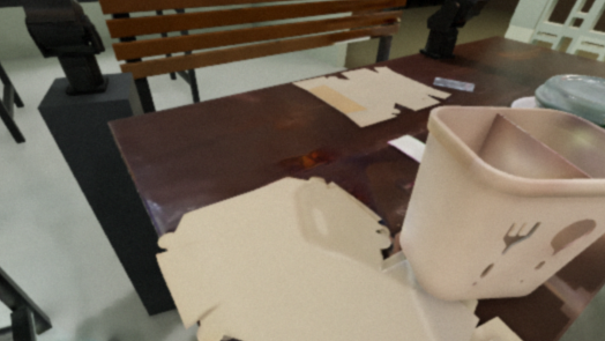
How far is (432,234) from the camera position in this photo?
23.7 cm

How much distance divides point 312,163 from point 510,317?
26.1 centimetres

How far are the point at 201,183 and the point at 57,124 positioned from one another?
1.182 ft

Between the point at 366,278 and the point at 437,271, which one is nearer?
the point at 437,271

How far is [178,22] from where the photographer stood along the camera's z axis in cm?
83.5

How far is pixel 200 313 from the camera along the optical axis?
0.225m

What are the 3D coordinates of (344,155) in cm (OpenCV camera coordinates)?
(5.7, -1.8, 43.3)

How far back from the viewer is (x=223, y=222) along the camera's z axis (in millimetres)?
304

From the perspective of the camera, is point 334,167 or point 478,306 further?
point 334,167

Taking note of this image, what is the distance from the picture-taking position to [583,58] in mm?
874

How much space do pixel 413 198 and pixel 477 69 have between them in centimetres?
63.6

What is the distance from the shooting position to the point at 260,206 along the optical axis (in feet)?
1.074

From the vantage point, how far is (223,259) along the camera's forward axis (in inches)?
10.57

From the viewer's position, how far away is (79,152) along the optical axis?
0.567 metres

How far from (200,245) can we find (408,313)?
18.9cm

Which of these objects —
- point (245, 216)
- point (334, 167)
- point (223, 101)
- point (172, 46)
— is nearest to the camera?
point (245, 216)

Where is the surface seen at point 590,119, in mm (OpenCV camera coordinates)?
(227, -38, 256)

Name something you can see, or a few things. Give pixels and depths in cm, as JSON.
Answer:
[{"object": "beige plastic container", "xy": [564, 194], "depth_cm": 17.7}, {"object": "flattened beige cardboard box", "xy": [358, 93], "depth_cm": 60.7}]
